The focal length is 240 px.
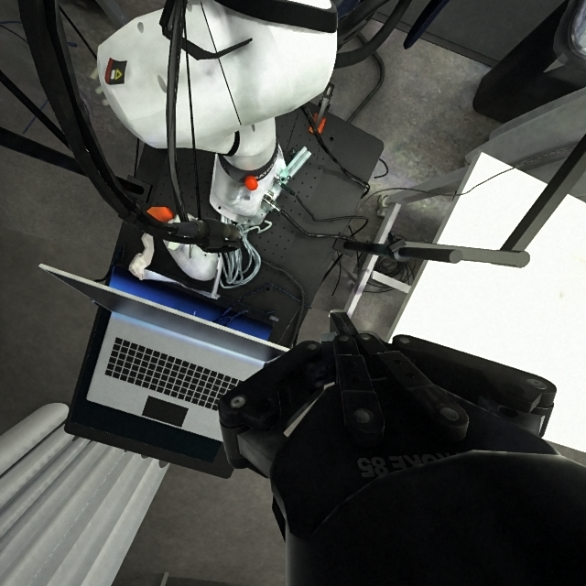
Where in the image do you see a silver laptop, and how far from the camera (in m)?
(168,350), 0.615 m

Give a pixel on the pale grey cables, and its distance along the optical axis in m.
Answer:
[233,261], 0.656 m

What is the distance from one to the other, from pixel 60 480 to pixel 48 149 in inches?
68.52

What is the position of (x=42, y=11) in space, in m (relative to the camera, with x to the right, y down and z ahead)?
(-0.057, -0.064, 0.055)

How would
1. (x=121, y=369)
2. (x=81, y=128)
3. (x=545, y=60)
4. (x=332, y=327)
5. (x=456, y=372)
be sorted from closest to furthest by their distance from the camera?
(x=81, y=128) < (x=456, y=372) < (x=332, y=327) < (x=121, y=369) < (x=545, y=60)

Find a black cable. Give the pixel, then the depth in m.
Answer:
[338,235], 0.660 m

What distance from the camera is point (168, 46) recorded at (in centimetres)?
21.8

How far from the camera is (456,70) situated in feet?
4.15

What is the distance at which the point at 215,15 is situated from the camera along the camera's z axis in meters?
0.21

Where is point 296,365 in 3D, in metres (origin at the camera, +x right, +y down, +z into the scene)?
(0.001, 0.032, 0.108)

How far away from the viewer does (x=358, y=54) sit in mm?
729

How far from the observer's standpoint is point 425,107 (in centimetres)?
129.7

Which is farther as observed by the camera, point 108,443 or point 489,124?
point 489,124

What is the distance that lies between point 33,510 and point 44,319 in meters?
0.96

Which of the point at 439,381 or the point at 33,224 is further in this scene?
the point at 33,224

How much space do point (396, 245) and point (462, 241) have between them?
0.50 metres

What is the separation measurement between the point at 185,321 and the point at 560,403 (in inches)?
50.98

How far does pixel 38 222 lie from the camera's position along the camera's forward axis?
52.00 inches

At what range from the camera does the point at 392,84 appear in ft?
4.15

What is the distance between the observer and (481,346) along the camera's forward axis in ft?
2.64
